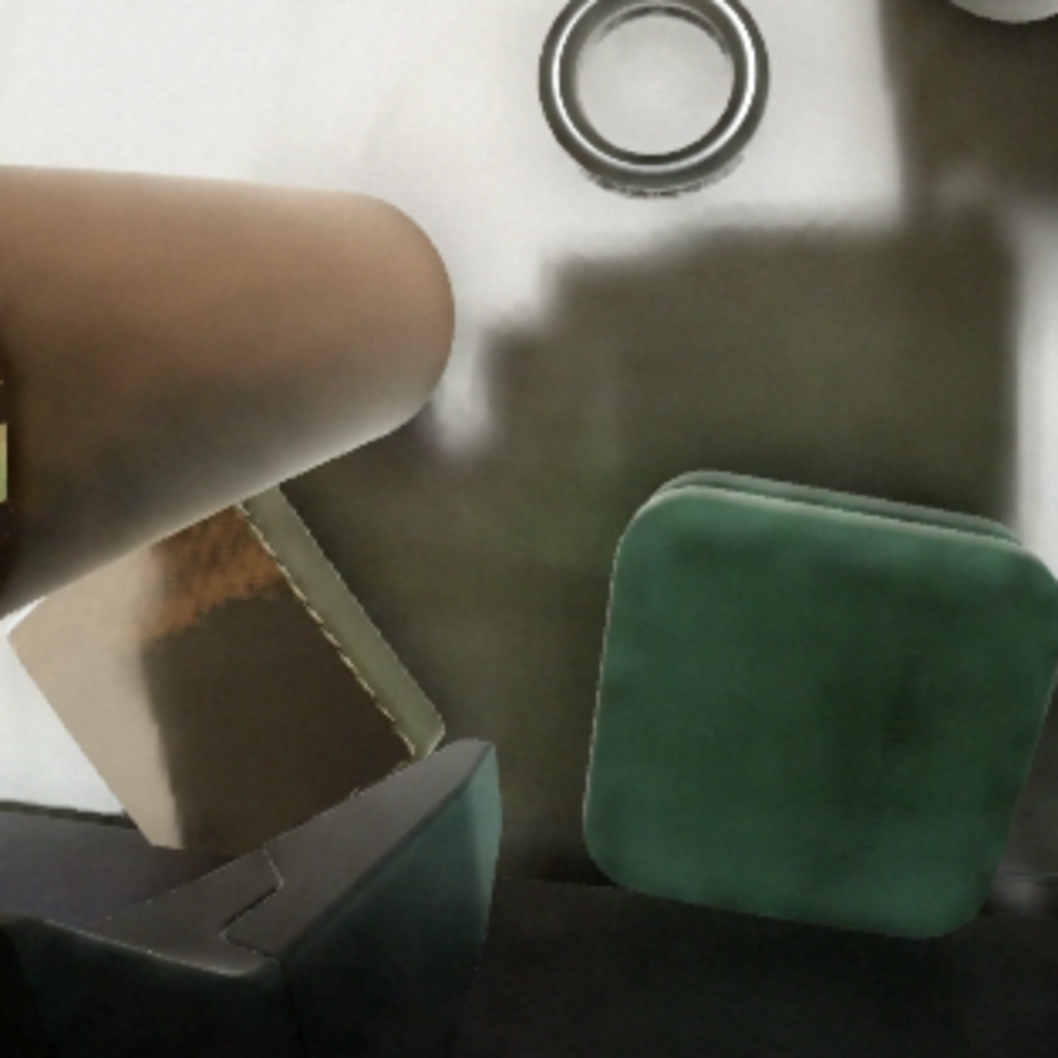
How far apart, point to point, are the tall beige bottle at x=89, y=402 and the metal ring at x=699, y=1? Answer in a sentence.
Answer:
They're about 3.4 in apart.
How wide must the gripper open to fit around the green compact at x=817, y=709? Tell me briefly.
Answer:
The green compact at x=817, y=709: about 2.0 in.
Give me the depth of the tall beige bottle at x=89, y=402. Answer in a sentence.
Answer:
I'd estimate 2.3 in.
